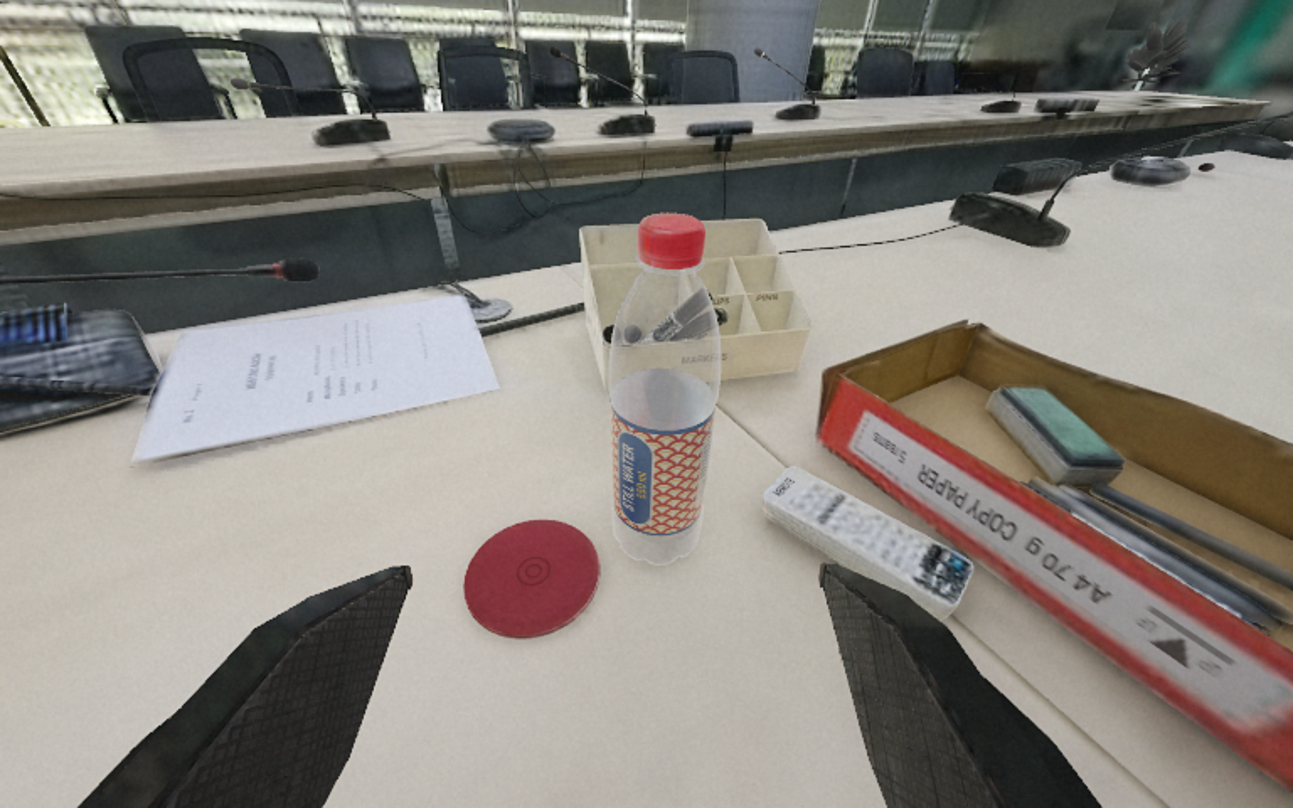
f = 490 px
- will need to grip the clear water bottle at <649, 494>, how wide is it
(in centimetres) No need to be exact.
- 6 centimetres
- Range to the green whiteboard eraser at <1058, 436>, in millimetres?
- 410 millimetres
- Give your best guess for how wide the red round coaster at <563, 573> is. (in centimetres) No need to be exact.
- 9 centimetres
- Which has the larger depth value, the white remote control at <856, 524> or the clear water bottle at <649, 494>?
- the white remote control
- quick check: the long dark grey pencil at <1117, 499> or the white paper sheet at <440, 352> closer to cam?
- the long dark grey pencil
